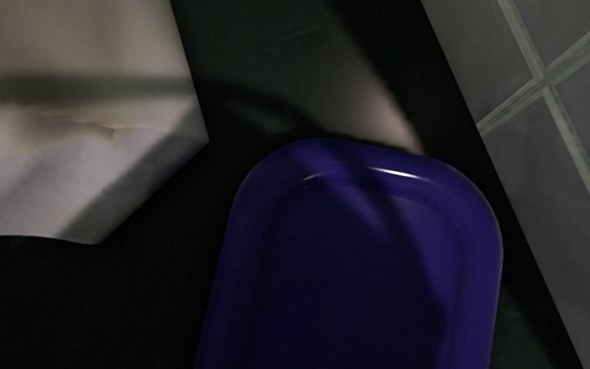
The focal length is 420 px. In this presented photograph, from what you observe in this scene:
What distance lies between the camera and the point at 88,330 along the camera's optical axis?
0.117 m

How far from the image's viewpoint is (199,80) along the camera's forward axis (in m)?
0.129

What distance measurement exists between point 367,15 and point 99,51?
8.2 cm

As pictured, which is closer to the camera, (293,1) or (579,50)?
(579,50)

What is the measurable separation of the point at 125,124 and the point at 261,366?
0.198 feet

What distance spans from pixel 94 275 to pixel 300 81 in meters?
0.082

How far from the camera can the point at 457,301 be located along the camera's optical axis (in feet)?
0.310

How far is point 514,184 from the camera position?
0.379ft

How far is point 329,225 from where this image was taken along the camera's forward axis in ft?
0.323

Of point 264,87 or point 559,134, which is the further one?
point 264,87

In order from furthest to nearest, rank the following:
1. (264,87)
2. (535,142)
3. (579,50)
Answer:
(264,87), (535,142), (579,50)

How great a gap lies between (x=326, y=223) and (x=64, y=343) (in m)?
0.081

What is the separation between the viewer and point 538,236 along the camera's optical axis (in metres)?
0.112

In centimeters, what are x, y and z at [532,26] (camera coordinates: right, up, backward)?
(5.1, 3.4, -8.9)

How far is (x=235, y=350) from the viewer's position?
93mm

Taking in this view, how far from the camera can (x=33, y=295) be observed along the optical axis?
0.390 ft

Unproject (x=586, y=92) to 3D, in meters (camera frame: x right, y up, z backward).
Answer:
(0.057, 0.018, -0.080)

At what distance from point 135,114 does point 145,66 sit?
17 millimetres

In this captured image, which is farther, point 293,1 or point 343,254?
point 293,1

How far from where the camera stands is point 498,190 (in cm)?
12.0

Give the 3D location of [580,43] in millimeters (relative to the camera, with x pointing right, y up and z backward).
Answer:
(54, 26, -78)

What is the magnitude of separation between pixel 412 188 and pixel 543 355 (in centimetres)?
6.2

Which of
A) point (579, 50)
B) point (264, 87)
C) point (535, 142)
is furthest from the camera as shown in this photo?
point (264, 87)
